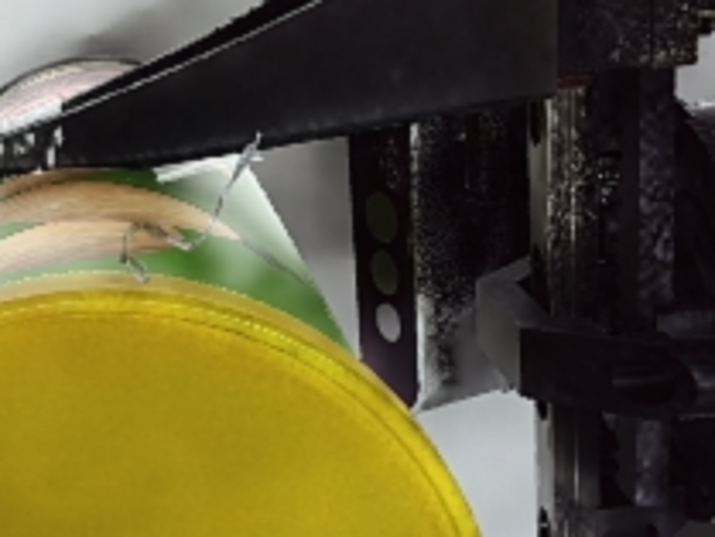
what is distance of the surface at column 189, row 439 to the camera
Report lengths in inches. Just the number.
5.3
Which one is less deep in the scene, the surface at column 607, row 528 or the surface at column 326, row 261?
surface at column 607, row 528
How far from the camera would you say the surface at column 165, row 18 is? Report lengths in inches. Just the number.
12.9
Work out how far the surface at column 193, row 29 is from the camera's viewpoint. Report lengths in inches. Just the number.
13.0
Say the depth of the surface at column 135, row 442. Report lengths in inches. Just the number.
5.2
Distance of the surface at column 398, row 490 from the lens? Report lengths in inches. Just the number.
5.4
